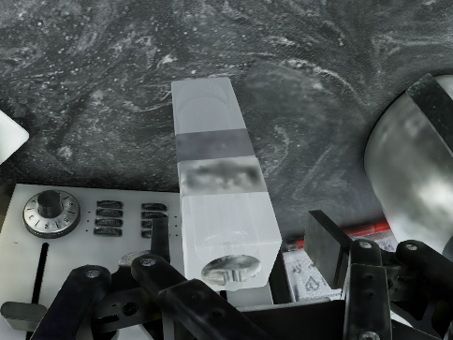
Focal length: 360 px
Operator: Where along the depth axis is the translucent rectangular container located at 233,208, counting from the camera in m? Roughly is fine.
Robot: 0.17 metres
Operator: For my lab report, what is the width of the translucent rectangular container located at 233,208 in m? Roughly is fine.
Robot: 0.05 metres
